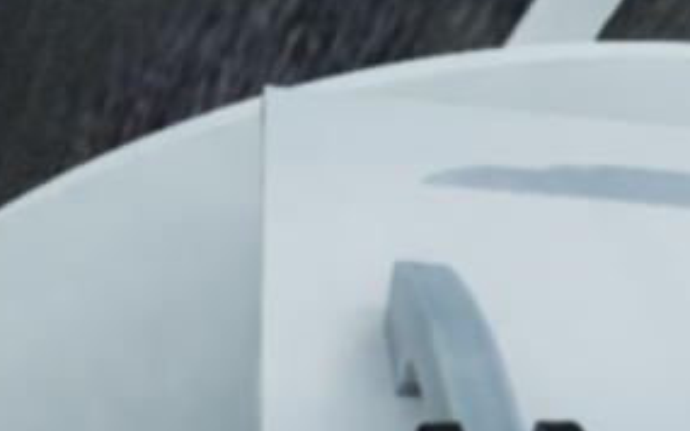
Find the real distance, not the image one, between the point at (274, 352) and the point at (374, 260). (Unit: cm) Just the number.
4.9
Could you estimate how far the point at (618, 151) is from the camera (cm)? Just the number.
35.5
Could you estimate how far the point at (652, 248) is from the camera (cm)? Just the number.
29.8
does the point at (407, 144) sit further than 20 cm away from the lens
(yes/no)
yes
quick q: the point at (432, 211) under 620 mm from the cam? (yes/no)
yes
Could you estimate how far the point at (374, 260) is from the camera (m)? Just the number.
0.272
